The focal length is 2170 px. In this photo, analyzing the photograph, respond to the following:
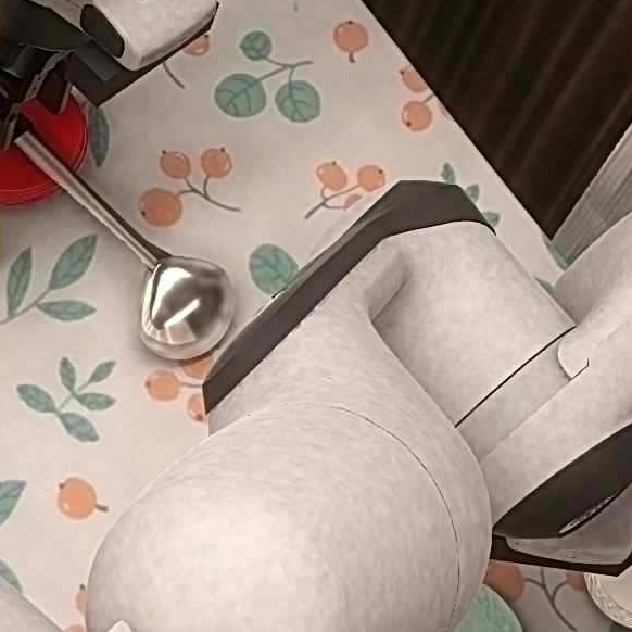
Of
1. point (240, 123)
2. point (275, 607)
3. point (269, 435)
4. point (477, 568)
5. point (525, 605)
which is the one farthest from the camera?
point (240, 123)

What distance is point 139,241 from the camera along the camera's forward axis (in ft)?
4.334

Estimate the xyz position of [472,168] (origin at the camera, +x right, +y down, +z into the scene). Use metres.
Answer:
(0.103, -0.096, 1.416)

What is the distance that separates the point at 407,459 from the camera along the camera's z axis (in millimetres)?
756

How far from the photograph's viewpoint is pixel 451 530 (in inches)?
29.84

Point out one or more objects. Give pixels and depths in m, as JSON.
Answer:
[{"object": "silver ladle", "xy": [176, 324], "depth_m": 1.309}]

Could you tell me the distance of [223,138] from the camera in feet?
4.592

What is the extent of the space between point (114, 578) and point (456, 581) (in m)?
0.131

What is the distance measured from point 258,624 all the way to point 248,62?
2.599 feet

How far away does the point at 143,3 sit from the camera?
1.164 metres

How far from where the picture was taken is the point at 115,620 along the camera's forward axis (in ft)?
2.273

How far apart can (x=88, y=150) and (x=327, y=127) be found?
0.512ft

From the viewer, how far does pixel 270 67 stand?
142.4cm

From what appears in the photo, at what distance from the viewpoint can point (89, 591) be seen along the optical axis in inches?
27.85

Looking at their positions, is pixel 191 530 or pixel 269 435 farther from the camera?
pixel 269 435

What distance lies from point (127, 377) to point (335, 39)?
27.7 centimetres

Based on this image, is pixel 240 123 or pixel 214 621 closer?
pixel 214 621

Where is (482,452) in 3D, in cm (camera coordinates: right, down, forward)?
(7.5, 6.1, 98.0)
